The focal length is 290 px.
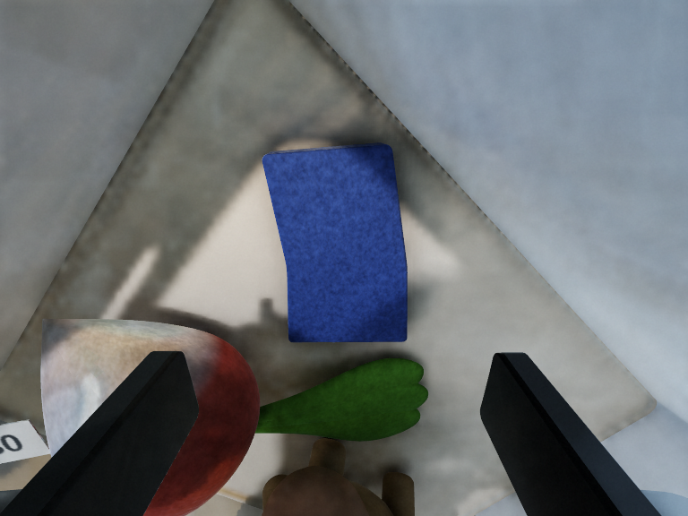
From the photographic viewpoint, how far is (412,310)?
0.161 meters

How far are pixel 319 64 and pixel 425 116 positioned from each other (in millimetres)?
49

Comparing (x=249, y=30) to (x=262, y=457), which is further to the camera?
(x=262, y=457)

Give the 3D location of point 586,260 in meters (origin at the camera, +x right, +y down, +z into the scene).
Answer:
(0.076, 0.001, 0.090)

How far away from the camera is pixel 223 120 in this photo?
0.376ft

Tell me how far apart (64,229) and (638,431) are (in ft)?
1.207

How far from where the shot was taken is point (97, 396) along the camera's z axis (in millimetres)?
96

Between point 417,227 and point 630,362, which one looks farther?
point 630,362

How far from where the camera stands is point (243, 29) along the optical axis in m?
0.103

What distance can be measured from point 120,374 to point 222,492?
178 mm

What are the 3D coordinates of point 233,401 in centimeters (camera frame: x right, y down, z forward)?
(-4.5, 5.9, 11.7)

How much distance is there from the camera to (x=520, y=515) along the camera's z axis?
9.15 inches

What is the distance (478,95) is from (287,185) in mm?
72

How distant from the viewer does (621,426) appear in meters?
0.218

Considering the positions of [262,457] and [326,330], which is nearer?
[326,330]

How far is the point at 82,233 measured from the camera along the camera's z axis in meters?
0.126

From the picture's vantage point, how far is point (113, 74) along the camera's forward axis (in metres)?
0.081
